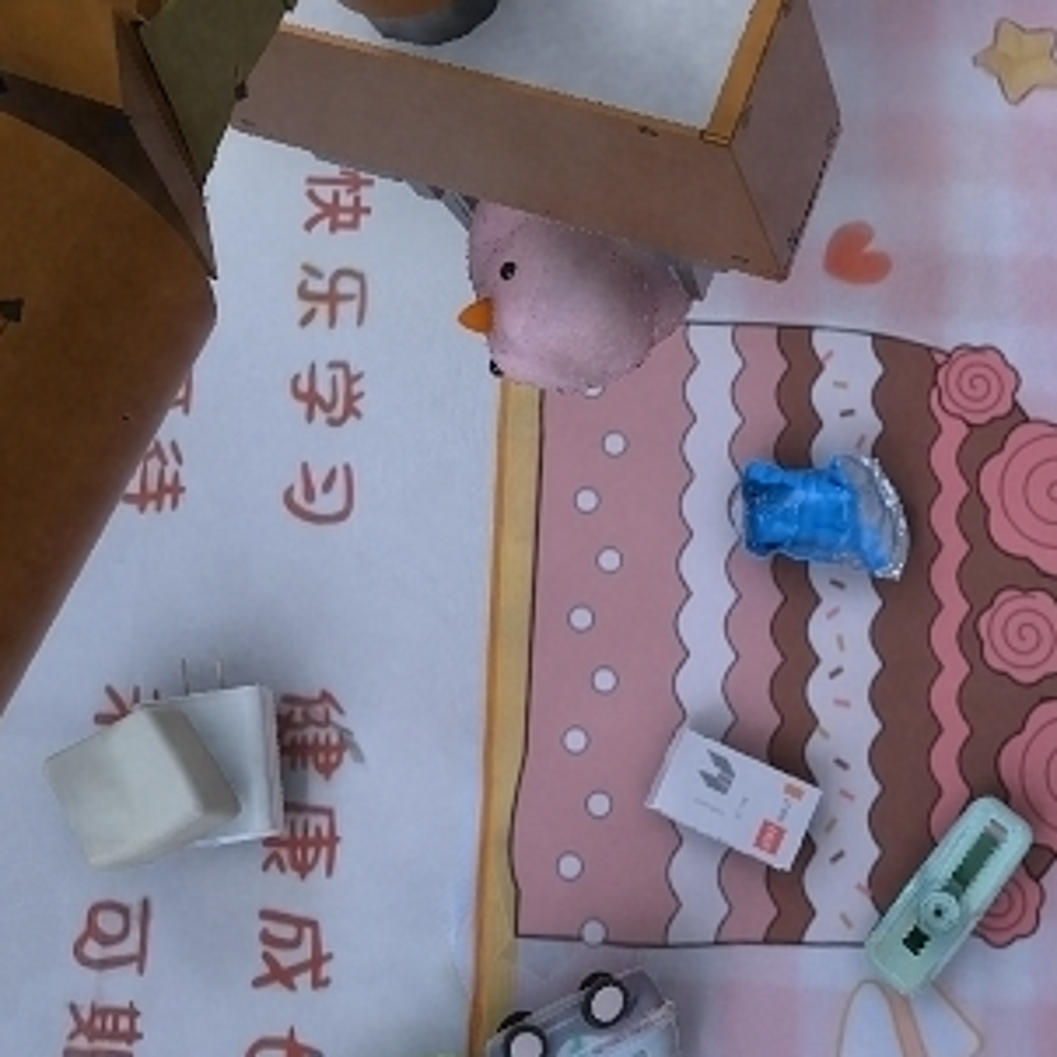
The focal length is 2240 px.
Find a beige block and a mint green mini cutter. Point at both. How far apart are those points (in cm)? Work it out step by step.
Beige block: pixel (145, 775), depth ≈ 72.4 cm
Mint green mini cutter: pixel (932, 918), depth ≈ 72.9 cm
Offset across the image ≈ 25.9 cm
Depth offset = 72.9 − 72.4 = 0.5 cm
Straight-line distance = √(offset across the image² + depth offset²) = √(25.9² + 0.5²) = 25.9 cm
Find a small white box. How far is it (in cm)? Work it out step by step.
Position in the image: (729, 792)
Edges: (661, 765), (804, 831)
Apparent size = √((804 − 661)² + (831 − 765)²) = 157 px
Physical size ≈ 5.2 cm
Depth = focal length × physical size ÷ apparent size = 2240 × 5.2 ÷ 157 = 74.2 cm
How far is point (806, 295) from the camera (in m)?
0.81
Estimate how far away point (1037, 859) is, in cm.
75.1
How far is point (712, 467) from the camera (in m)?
0.80
